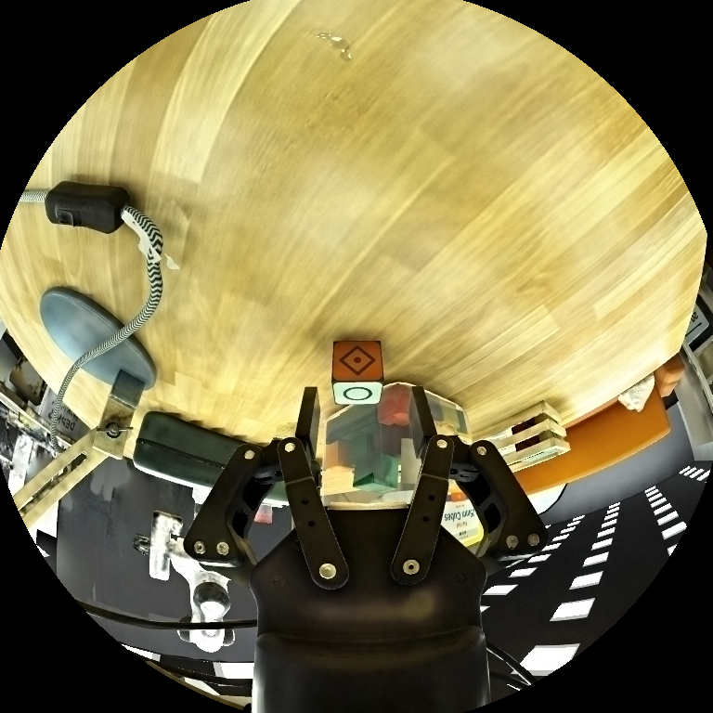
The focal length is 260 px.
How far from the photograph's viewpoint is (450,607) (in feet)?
0.16

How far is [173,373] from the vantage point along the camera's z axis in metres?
0.19

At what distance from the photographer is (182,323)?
0.14 meters

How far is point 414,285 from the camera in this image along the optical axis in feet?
0.41

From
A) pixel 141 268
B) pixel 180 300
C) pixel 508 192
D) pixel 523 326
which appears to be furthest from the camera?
pixel 523 326

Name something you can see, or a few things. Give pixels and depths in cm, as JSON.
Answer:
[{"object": "desk lamp", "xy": [130, 375], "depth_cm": 17.2}, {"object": "cube", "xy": [354, 374], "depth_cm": 14.3}, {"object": "wooden box", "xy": [544, 429], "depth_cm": 23.3}, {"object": "black inline lamp switch", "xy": [102, 217], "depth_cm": 6.0}]

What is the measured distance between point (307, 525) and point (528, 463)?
0.39 meters

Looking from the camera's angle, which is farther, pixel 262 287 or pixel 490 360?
pixel 490 360

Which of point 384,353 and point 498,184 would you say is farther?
point 384,353

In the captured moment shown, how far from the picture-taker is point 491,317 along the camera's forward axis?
141 mm

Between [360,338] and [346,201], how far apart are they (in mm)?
85

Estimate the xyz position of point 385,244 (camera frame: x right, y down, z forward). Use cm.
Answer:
(1.3, -4.9, 10.5)

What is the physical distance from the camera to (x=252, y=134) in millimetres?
62

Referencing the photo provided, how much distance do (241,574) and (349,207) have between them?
146mm

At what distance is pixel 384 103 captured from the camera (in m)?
0.06

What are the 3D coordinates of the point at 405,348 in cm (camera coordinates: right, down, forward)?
(3.2, -0.5, 16.6)

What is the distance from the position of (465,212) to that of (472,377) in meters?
0.14

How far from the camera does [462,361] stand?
179mm
